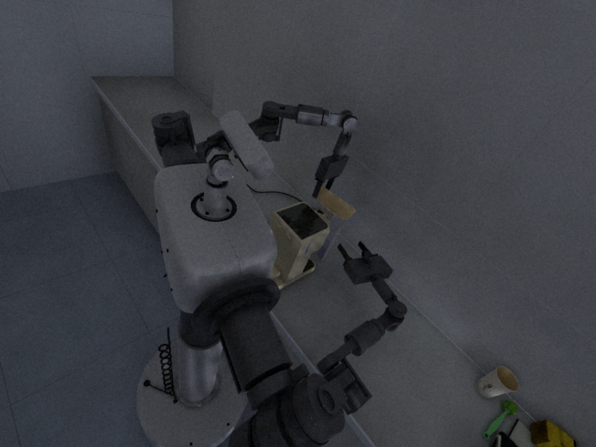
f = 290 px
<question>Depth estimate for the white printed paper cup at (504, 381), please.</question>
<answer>110.2 centimeters</answer>
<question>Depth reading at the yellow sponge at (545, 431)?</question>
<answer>100.7 centimeters</answer>
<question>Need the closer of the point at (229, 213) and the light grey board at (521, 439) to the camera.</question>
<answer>the point at (229, 213)</answer>
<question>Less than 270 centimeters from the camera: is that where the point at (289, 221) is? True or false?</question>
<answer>true</answer>
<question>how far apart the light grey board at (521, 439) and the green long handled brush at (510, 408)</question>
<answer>9.6 centimeters</answer>
